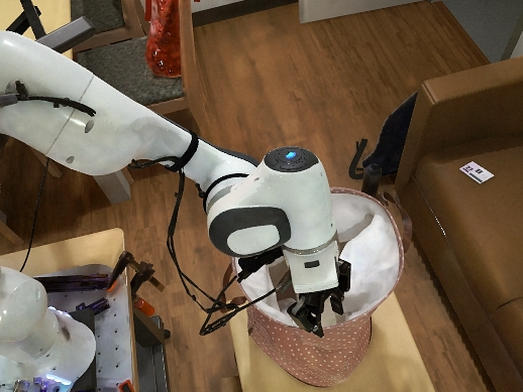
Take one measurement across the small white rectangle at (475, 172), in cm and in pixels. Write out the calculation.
Physical size ≈ 8.4 cm
Edge pixels: (466, 165), (487, 180)
Apparent size = sqrt((487 - 466)^2 + (180 - 165)^2) = 26 px
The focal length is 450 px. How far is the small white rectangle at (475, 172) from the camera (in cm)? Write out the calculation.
Depth = focal length * physical size / apparent size = 450 * 8.4 / 26 = 145.4 cm
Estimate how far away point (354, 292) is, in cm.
96.2
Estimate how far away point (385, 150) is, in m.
2.065
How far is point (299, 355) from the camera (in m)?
1.020
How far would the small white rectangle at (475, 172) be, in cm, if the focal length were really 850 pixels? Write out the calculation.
Depth = focal length * physical size / apparent size = 850 * 8.4 / 26 = 274.6 cm
